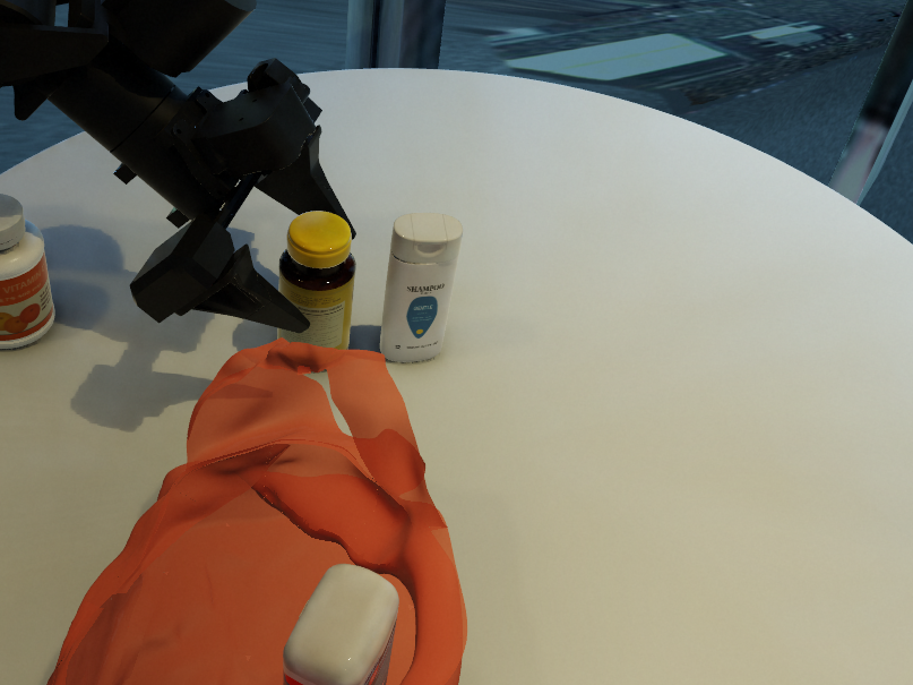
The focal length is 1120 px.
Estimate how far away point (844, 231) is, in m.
1.008
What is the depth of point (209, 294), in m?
0.659
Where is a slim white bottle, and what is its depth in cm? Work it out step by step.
Pixel: (421, 336)
Endpoints: (383, 304), (449, 312)
Size in pixels = sqrt((449 - 383)^2 + (312 - 304)^2) = 66 px
Physical size ≈ 4.6 cm
Distance = focal length * physical size / size in pixels = 1120 * 4.6 / 66 = 78.1 cm
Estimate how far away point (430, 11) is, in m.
1.625
